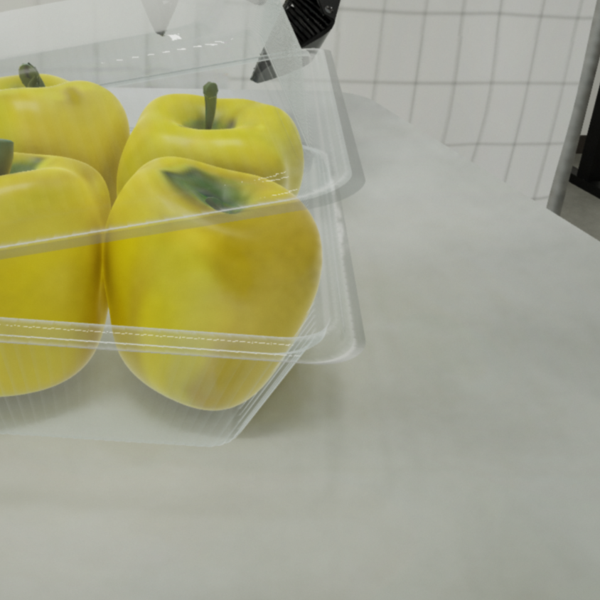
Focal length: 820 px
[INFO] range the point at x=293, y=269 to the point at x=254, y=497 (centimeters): 7
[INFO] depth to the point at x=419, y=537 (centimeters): 25
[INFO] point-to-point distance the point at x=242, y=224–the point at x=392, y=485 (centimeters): 10
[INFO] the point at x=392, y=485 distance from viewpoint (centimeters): 27
